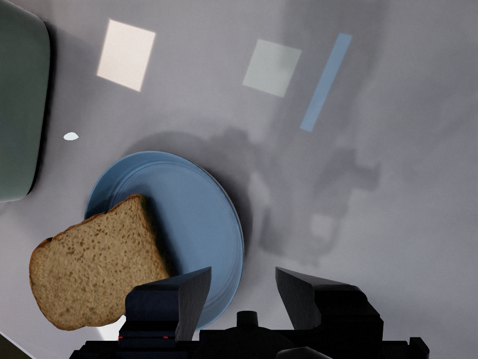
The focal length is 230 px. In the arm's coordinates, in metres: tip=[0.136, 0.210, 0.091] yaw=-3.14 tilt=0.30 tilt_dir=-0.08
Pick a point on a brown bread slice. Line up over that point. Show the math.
Brown bread slice: pixel (80, 267)
Where the gripper would land: (257, 246)
Gap right in the image ≈ -0.193 m
Gap up in the image ≈ -0.026 m
Image right, in the arm's axes = (cos(yaw), sin(yaw)) = (cos(-3.14), sin(-3.14)) = (-1.000, -0.002)
Image up, in the arm's axes = (-sin(yaw), cos(yaw)) = (0.002, -1.000)
Move = gap right × image right + gap up × image up = -0.193 × (-1.000, -0.002) + (-0.026) × (0.002, -1.000) = (0.193, 0.026) m
New position = tip + move = (0.136, 0.210) + (0.193, 0.026) = (0.329, 0.236) m
Length of the move = √(0.193² + 0.026²) = 0.195 m
Lined up already (within 0.02 m)? 0.195 ≥ 0.02, so no
